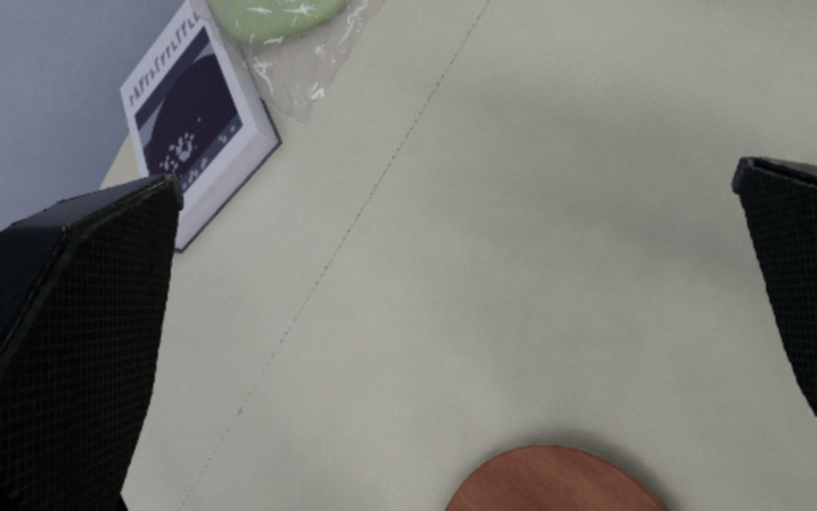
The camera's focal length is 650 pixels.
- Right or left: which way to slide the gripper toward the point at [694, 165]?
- Right.
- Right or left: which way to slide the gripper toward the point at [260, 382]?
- Left.
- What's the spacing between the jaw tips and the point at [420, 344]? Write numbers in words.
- Thirteen inches.
